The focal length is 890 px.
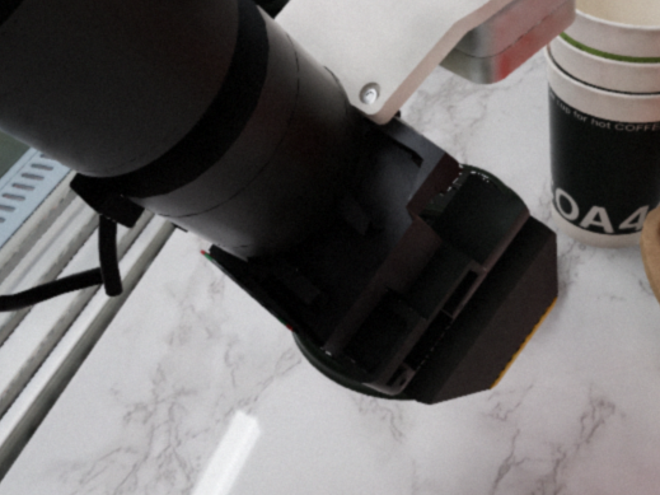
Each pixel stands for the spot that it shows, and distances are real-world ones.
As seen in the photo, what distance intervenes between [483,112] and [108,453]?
337 millimetres

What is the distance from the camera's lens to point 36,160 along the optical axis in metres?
0.613

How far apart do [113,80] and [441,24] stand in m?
0.094

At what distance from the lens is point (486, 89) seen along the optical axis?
24.67 inches

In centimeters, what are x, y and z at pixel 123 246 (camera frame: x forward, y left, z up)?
(55.2, 12.8, 0.1)

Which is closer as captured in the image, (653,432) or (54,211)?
(653,432)

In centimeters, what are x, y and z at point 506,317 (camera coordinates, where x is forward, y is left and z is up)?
(25.1, -5.0, -2.0)

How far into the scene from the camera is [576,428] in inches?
16.39

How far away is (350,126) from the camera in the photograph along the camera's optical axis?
0.231 m

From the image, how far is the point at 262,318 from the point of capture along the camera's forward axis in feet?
1.590

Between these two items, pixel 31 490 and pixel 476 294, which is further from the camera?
pixel 31 490

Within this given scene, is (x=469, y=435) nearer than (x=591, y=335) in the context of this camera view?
Yes

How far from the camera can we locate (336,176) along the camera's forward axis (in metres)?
0.228

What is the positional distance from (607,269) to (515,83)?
19.1 centimetres

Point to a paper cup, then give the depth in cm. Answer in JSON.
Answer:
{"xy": [635, 74], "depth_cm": 41.1}

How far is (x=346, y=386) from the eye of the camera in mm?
311

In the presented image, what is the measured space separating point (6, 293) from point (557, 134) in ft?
1.064

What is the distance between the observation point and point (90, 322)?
1.628ft
